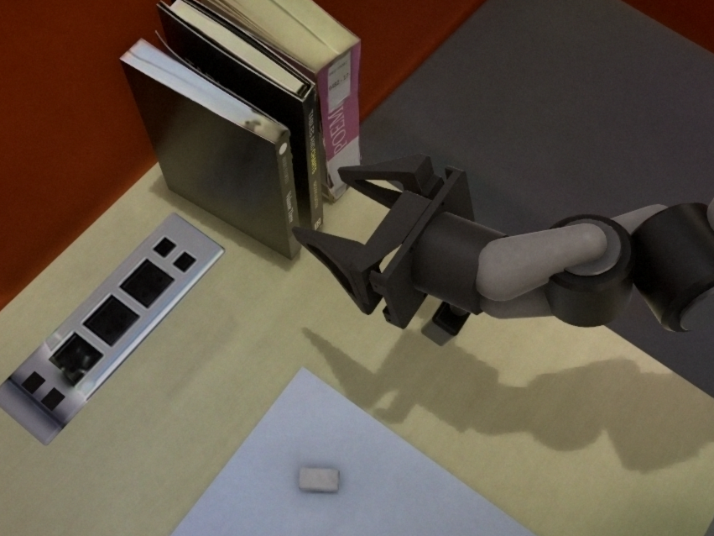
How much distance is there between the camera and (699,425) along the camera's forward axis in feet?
2.25

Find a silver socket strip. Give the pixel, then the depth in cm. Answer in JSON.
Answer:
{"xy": [74, 358], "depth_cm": 69.4}

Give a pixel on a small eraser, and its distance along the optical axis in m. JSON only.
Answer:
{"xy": [331, 478], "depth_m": 0.646}

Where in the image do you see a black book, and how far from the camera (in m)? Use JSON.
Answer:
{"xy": [197, 157], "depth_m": 0.664}

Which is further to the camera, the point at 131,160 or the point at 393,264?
the point at 131,160

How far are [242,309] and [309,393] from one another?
0.329 ft

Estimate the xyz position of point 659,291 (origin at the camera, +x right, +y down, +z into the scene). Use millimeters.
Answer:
(180, 14, 471)

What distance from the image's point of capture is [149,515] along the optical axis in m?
0.64

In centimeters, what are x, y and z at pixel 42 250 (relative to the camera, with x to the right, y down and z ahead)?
(-29.0, -1.6, 72.9)

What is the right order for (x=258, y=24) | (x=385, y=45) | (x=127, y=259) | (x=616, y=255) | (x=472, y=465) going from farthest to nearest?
(x=385, y=45) > (x=127, y=259) > (x=472, y=465) > (x=258, y=24) > (x=616, y=255)

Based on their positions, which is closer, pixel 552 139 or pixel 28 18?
pixel 28 18

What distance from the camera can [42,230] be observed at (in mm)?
711

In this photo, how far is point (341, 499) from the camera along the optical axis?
650 millimetres

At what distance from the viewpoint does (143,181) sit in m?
0.77

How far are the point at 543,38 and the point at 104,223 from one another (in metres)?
0.78

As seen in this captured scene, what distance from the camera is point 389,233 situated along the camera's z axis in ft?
1.71

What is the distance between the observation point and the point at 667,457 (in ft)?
2.21

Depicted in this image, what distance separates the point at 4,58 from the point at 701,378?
868mm

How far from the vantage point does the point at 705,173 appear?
3.726ft

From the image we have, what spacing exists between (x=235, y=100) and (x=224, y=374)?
0.805 ft
